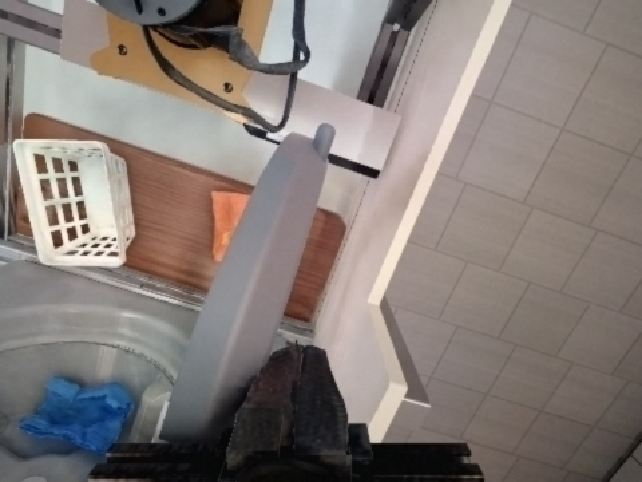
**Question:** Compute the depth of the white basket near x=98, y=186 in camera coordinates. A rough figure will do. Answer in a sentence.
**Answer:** Measured from the camera, the white basket near x=98, y=186 is 41cm away.

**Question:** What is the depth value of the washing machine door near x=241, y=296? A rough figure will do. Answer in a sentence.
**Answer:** From the viewpoint of this photo, the washing machine door near x=241, y=296 is 10cm away.

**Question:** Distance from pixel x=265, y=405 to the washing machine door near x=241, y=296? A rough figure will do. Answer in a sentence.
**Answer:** The Euclidean distance from the washing machine door near x=241, y=296 to pixel x=265, y=405 measures 3cm.

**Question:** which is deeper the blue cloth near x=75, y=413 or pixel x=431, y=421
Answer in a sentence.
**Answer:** In terms of distance to the camera, between the blue cloth near x=75, y=413 and pixel x=431, y=421 the larger belongs to pixel x=431, y=421.

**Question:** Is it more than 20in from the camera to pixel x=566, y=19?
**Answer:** Yes

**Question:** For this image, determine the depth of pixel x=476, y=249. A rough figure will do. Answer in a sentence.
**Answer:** Relative to the camera, pixel x=476, y=249 sits at a depth of 133cm.

